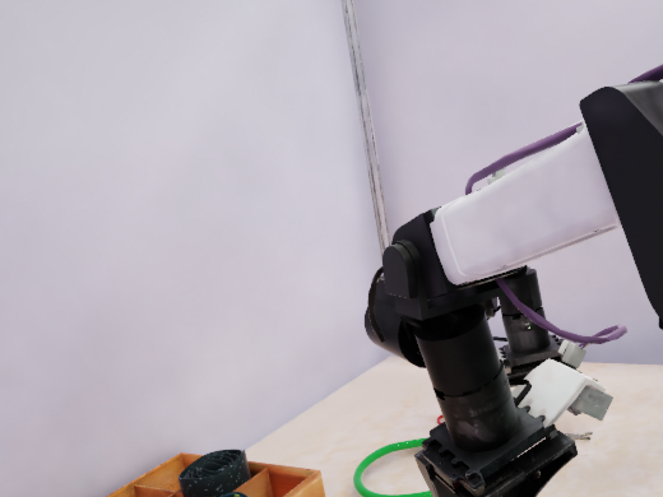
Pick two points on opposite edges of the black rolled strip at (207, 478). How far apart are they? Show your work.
Actual size ≈ 8.9 cm
Edge pixels: (181, 490), (247, 460)
Size in pixels = √((247 - 181)² + (490 - 460)²) = 72 px
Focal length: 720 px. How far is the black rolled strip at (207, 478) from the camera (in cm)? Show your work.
Depth = focal length · actual size / size in pixels = 720 · 8.9 / 72 = 89.0 cm
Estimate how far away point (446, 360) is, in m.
0.527
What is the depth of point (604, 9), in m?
1.218
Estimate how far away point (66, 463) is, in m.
0.910
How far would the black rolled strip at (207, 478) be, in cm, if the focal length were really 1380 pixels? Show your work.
Depth = focal length · actual size / size in pixels = 1380 · 8.9 / 72 = 170.6 cm
